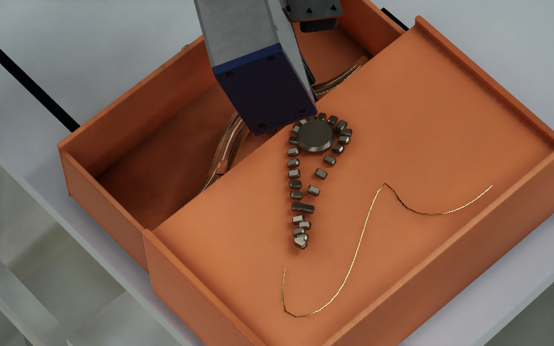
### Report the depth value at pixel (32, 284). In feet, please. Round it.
8 ft.

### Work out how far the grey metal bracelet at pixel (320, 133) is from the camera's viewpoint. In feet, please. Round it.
5 ft.

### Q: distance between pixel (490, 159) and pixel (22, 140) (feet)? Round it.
1 ft.

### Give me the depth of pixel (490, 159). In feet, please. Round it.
5 ft.

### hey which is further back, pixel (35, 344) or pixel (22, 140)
Pixel (35, 344).

